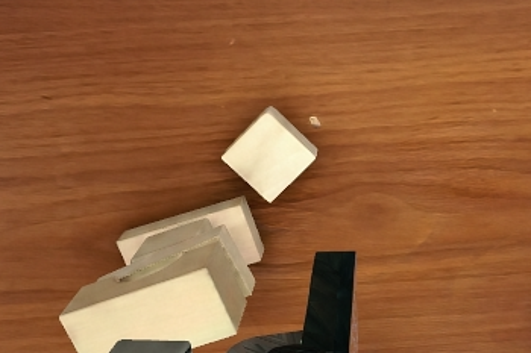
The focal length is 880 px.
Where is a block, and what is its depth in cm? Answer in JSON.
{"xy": [157, 246], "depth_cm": 37.6}
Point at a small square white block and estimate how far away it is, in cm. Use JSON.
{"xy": [270, 152], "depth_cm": 38.2}
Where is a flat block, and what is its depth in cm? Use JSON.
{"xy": [246, 278], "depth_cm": 36.3}
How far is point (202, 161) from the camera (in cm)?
39.9
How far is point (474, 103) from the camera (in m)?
0.39
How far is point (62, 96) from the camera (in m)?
0.39
